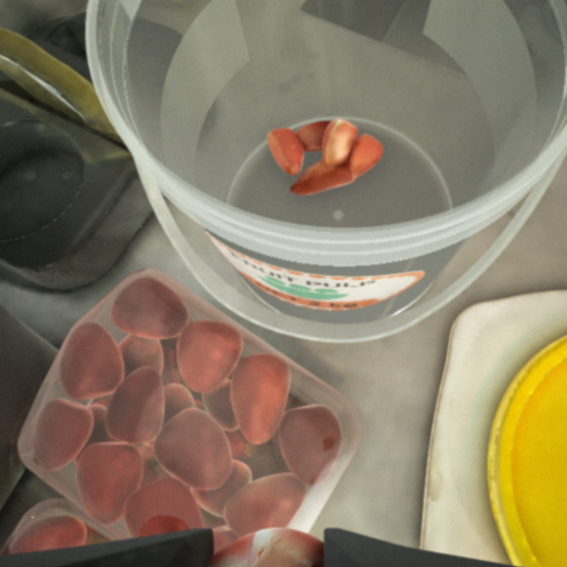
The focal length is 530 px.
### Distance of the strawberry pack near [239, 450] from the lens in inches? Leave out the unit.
9.7

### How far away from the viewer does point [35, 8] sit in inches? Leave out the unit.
13.6

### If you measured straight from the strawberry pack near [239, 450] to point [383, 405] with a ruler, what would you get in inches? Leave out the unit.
3.6

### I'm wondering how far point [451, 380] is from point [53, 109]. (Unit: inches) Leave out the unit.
12.2

